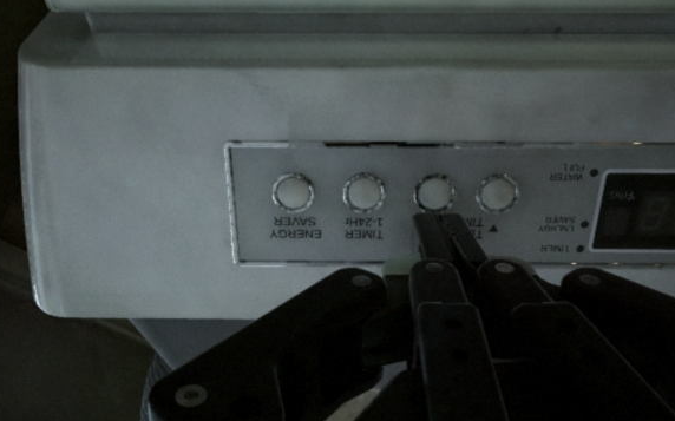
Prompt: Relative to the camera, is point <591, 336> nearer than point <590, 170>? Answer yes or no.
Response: yes

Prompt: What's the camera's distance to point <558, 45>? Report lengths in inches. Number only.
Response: 7.0

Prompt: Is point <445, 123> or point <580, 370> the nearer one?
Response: point <580, 370>

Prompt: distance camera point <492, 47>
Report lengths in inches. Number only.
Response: 7.0

